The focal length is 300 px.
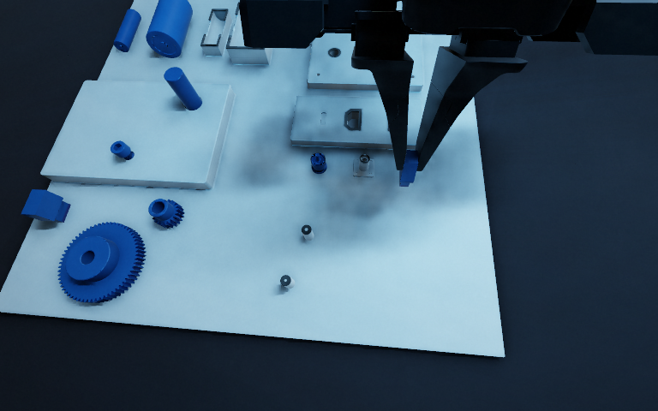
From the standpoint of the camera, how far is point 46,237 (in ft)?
0.82

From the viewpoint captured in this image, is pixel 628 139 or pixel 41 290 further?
pixel 628 139

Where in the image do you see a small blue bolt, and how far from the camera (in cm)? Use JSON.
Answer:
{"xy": [117, 150], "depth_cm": 24.5}

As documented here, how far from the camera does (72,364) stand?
0.22 m

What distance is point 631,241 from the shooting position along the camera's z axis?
9.16 inches

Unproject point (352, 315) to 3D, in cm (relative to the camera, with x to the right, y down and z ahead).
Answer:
(1.7, 8.0, 21.6)

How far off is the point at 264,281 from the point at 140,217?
0.12 m

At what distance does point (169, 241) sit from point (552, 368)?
0.30 metres

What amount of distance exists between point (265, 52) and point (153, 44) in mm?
117

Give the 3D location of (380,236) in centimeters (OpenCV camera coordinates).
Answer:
(4.1, 2.5, 23.6)

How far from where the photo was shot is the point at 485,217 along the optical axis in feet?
0.78

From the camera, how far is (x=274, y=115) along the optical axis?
0.934ft

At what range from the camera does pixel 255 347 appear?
21.8cm

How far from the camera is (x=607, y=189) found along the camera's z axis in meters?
0.25

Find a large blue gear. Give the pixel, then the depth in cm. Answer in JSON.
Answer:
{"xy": [91, 268], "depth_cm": 21.7}

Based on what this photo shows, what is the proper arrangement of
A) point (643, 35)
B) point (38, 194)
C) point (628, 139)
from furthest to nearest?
point (628, 139) → point (38, 194) → point (643, 35)

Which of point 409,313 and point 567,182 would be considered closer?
point 409,313

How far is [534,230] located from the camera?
0.24 meters

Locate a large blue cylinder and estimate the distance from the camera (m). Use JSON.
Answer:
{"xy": [175, 14], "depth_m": 0.302}

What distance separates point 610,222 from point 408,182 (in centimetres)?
17.8
